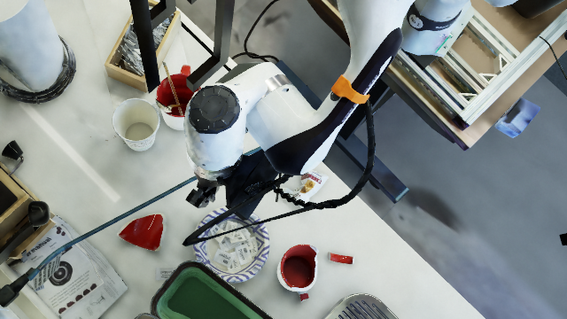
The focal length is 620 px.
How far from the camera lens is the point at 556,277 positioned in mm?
2252

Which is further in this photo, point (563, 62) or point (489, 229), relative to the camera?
point (563, 62)

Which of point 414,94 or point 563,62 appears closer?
point 414,94

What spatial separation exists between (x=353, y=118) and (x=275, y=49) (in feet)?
1.712

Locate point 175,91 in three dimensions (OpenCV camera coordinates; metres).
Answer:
(-0.222, -0.140, 1.289)

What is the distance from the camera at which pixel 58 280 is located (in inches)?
47.13

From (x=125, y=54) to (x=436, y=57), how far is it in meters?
0.720

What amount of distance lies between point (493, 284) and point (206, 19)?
141.4 centimetres

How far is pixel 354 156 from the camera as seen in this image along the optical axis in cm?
214.2

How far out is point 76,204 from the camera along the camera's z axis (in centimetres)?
124.4

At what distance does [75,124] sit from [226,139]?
564 millimetres

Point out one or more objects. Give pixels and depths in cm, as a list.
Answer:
- red shard (149, 237): 123.9 cm
- patterned paper cup (129, 123): 128.2 cm

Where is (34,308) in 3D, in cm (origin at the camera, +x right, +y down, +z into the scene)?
(-43.5, 26.0, 108.9)

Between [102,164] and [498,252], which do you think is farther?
[498,252]

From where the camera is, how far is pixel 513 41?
1.576 meters

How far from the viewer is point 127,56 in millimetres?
1291

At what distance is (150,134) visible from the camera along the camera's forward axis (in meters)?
1.293

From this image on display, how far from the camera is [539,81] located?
244.8cm
